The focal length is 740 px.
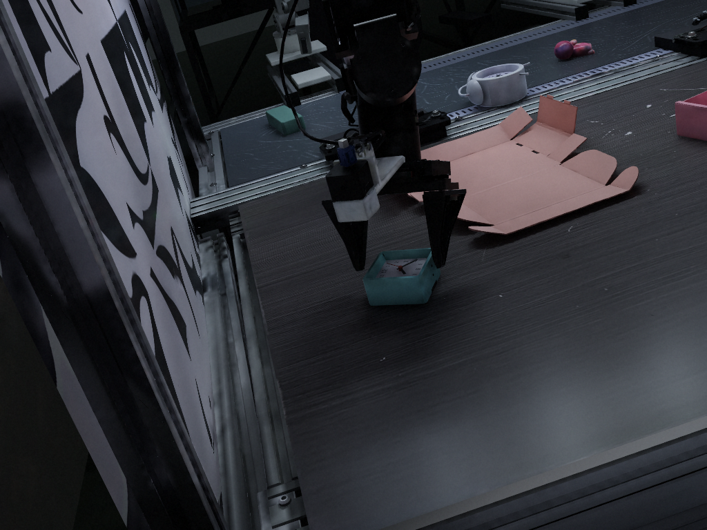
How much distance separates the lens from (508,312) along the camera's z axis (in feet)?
2.154

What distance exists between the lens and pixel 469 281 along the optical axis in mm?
723

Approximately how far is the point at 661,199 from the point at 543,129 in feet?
0.919

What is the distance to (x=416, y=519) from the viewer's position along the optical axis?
1.548ft

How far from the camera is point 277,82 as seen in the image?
5.646ft

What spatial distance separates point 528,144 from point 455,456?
23.91 inches

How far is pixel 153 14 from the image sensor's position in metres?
1.241

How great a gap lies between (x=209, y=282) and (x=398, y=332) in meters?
0.378

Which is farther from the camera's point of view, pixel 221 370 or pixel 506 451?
pixel 221 370

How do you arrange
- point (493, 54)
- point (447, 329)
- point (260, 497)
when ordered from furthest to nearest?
point (493, 54) > point (447, 329) > point (260, 497)

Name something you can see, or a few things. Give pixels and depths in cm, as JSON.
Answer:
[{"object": "white round alarm clock", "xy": [507, 81], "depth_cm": 119.0}, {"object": "orange unfolded cardboard box", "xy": [495, 177], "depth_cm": 94.1}, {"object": "pink toy", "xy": [580, 48], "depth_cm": 135.4}, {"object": "teal square clock", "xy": [408, 277], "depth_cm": 69.7}]

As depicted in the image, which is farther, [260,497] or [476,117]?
[476,117]

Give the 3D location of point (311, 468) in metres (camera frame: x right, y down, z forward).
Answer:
(-0.030, 0.147, 0.536)

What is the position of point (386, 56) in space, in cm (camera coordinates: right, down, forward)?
(2.8, -17.6, 62.8)

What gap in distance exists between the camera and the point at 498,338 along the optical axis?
625 millimetres

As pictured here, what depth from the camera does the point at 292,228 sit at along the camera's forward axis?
96.4 cm

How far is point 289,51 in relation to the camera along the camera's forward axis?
1.819 metres

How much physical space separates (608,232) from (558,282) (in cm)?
10.3
